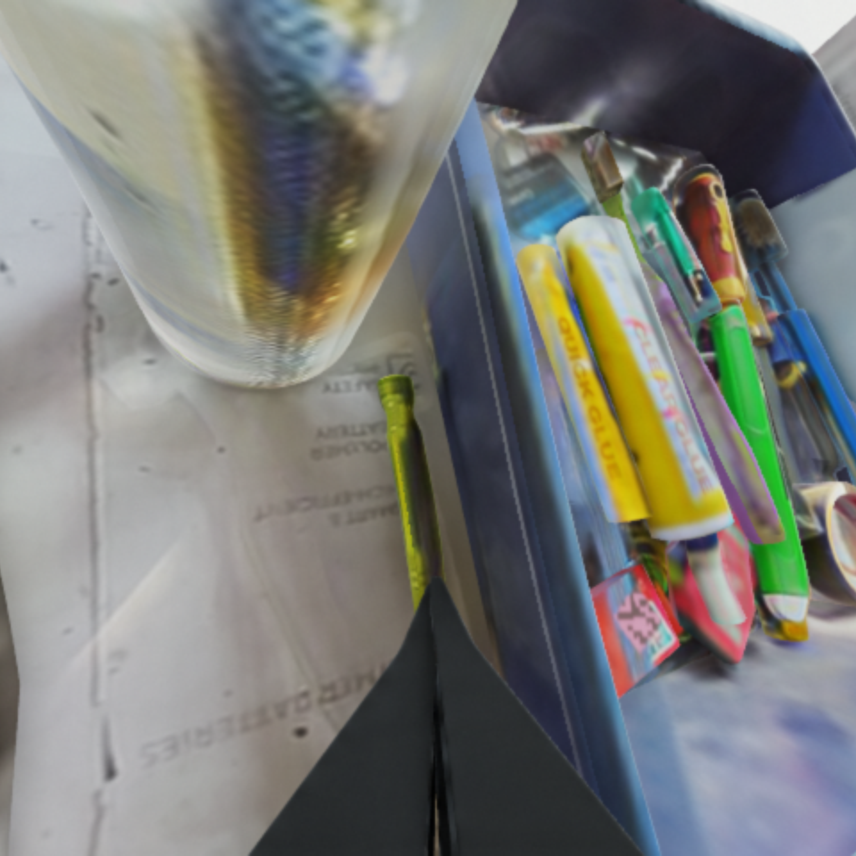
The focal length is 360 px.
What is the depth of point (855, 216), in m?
0.18
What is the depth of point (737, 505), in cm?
14.6
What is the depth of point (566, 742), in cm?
8.2
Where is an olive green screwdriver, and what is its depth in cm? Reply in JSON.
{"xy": [414, 535], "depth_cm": 11.4}
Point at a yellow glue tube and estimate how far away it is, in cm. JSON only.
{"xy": [605, 434], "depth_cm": 12.4}
